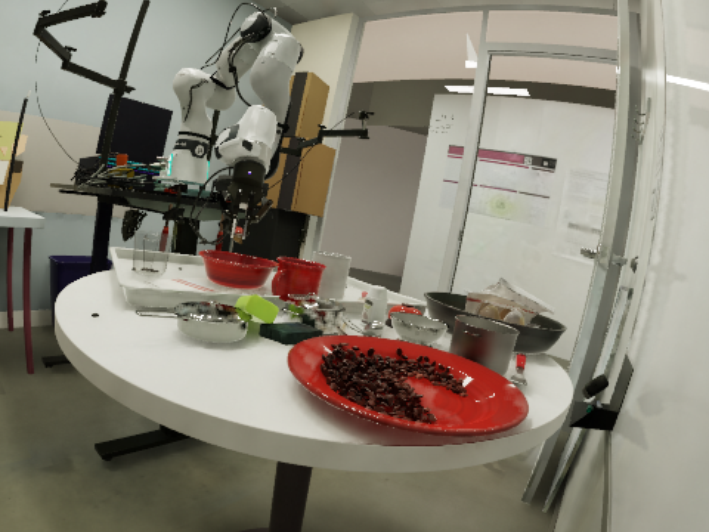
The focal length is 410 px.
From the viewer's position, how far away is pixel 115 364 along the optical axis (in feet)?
1.081

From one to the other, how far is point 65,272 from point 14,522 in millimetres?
1620

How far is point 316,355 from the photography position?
1.435ft

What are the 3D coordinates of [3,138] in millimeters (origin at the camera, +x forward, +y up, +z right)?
(1510, 721, -1846)

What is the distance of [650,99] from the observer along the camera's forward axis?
128.4cm

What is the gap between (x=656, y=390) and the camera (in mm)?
449

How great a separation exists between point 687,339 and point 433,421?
1.103 feet

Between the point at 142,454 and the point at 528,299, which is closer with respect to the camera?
the point at 528,299

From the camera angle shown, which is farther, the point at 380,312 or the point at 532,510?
the point at 532,510

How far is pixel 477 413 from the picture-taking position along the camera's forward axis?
38.4 centimetres

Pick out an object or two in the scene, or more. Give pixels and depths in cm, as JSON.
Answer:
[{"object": "small white shaker", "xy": [377, 311], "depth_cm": 68.4}, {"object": "red bowl", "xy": [254, 272], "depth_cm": 74.1}, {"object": "clear container", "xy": [149, 256], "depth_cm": 69.1}, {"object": "red large plate", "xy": [501, 398], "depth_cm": 39.8}, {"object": "grey saucepan", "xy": [483, 340], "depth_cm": 50.0}]

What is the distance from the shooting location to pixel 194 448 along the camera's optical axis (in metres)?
1.325

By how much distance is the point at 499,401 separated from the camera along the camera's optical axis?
39.1 cm

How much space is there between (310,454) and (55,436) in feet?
4.633

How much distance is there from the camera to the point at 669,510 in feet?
0.760

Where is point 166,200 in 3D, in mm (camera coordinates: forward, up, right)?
(1056, 192, -531)

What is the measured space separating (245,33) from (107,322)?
92.9 centimetres

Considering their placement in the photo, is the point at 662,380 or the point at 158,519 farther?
the point at 158,519
